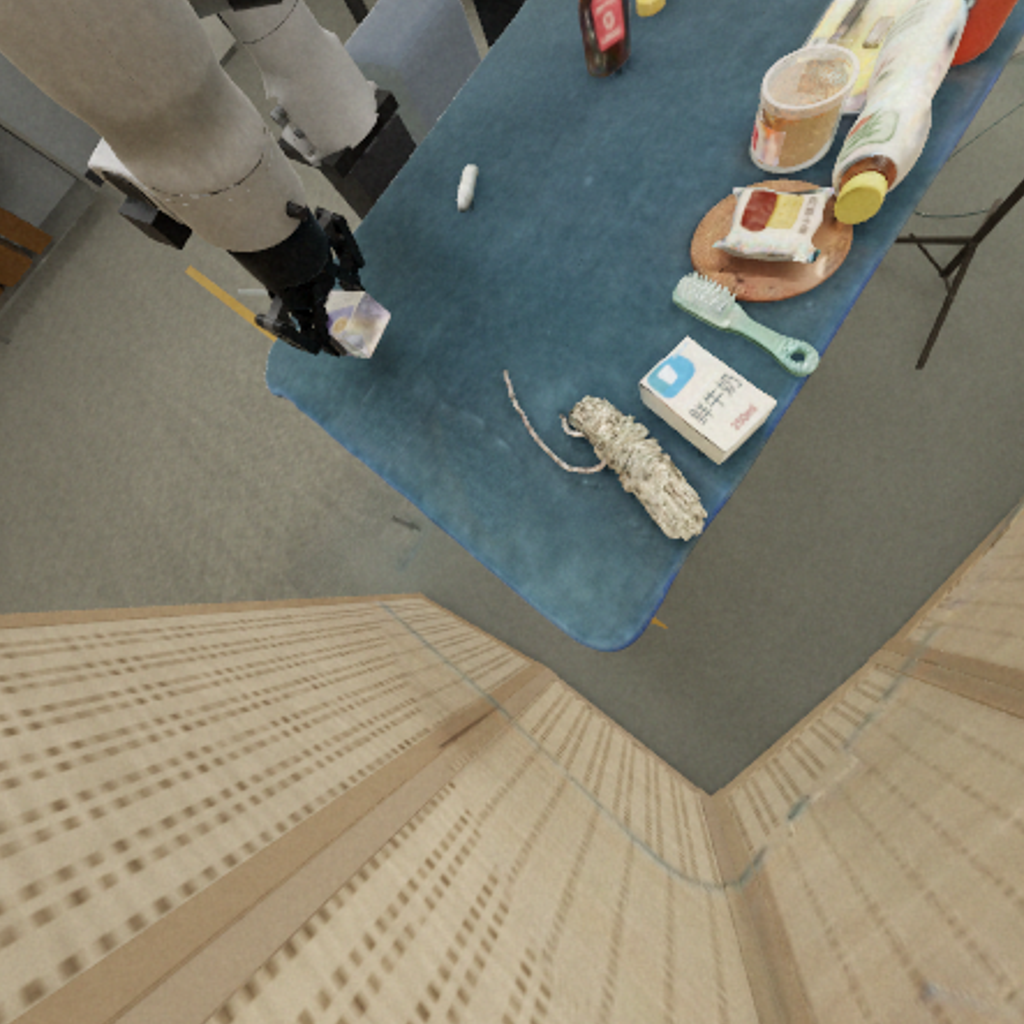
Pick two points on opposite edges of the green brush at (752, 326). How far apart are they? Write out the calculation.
Physical span ≈ 16.5 cm
Edges: (679, 283), (817, 365)
Apparent span = √((817 - 679)² + (365 - 283)²) = 161 px
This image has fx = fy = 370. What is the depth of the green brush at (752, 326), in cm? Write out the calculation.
Depth = focal length · physical span / apparent span = 370 · 16.5 / 161 = 37.9 cm
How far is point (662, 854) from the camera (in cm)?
59.0
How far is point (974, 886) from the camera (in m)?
0.397
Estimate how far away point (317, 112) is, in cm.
59.9
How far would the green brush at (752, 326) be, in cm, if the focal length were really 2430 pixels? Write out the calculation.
Depth = focal length · physical span / apparent span = 2430 · 16.5 / 161 = 249.0 cm
